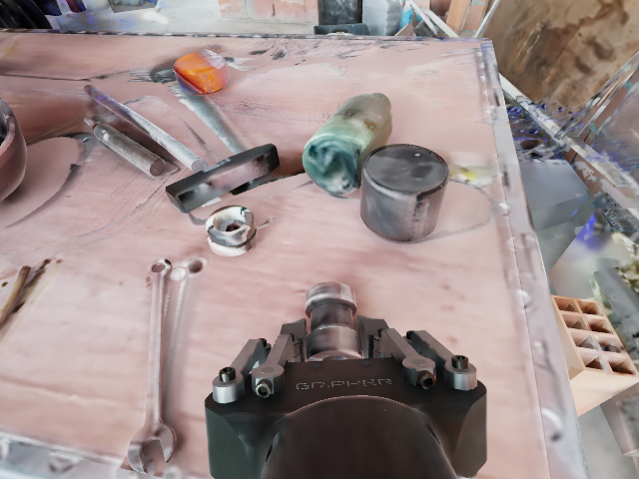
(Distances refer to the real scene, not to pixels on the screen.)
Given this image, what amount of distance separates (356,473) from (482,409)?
0.216ft

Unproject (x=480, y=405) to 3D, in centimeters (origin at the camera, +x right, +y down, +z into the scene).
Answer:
(5.0, 5.2, 10.9)

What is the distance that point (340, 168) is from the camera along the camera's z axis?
299 mm

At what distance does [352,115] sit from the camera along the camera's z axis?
1.021 ft

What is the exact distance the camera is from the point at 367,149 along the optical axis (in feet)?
0.99

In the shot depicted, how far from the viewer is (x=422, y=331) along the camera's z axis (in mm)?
149

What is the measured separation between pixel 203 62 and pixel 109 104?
0.13 m

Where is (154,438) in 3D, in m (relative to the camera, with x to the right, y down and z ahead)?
(-0.089, 0.108, 0.189)

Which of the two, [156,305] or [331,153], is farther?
[331,153]

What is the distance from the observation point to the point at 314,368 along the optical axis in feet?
0.44

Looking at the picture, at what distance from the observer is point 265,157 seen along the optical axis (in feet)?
1.09

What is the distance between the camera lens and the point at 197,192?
0.31 meters

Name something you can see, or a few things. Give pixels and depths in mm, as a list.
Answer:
- combination wrench [136,453]: 183 mm
- thin wooden stick [25,274]: 265 mm
- dark grey round can [397,228]: 270 mm
- green container [372,118]: 317 mm

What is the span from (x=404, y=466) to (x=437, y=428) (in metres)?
0.04

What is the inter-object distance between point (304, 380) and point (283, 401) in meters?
0.01

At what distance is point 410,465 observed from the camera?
0.07 metres

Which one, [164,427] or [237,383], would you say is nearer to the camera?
[237,383]
